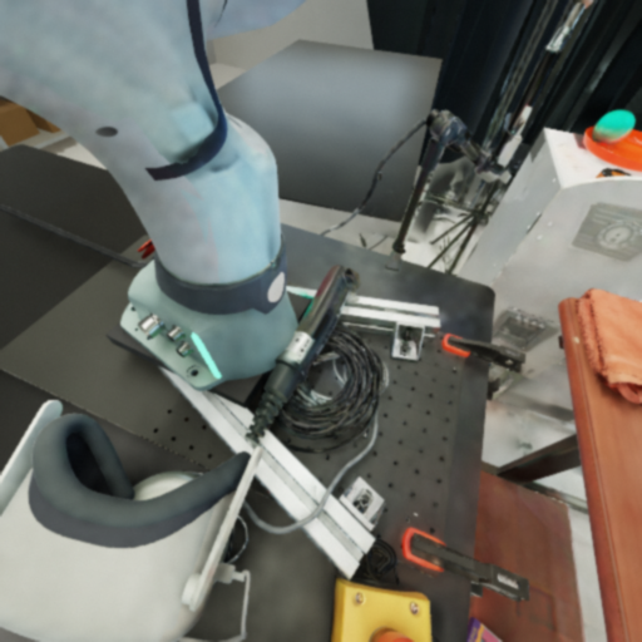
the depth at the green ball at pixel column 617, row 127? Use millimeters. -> 631
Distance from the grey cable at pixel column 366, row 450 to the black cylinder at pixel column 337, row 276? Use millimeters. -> 226
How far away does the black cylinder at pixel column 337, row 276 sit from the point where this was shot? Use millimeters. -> 423
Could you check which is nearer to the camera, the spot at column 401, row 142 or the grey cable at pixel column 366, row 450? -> grey cable at pixel column 366, row 450
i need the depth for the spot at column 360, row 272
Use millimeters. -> 568
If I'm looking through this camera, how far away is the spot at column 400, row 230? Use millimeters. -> 559
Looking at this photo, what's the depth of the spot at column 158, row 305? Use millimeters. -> 307
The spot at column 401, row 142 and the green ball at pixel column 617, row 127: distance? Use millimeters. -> 530
